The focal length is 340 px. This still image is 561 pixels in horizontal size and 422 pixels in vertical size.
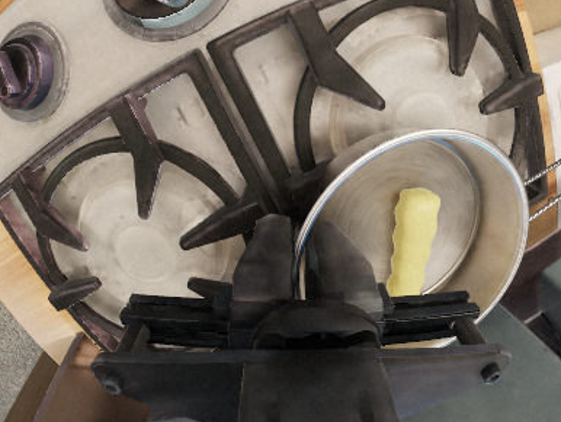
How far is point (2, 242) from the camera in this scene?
0.165 meters

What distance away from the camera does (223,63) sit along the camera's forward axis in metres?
0.117

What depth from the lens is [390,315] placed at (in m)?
0.082

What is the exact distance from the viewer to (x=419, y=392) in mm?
68

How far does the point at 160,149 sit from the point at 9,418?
80.4cm

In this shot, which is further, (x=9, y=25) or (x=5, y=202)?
(x=5, y=202)

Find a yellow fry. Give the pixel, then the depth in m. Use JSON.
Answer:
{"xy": [409, 216], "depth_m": 0.121}

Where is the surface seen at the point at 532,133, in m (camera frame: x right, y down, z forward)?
(0.128, -0.039, 0.136)

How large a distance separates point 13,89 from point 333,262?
5.51 inches

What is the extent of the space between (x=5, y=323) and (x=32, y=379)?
0.476m

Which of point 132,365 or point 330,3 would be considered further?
point 330,3

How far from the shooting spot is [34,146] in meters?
0.132

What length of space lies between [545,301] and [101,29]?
248 millimetres

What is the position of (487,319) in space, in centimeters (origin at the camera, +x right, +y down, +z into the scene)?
(9.7, 5.1, 13.3)

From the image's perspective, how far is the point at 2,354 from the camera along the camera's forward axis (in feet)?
3.078

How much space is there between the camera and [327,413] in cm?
5.0

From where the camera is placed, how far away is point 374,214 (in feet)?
0.439

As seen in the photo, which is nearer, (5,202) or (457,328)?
(457,328)
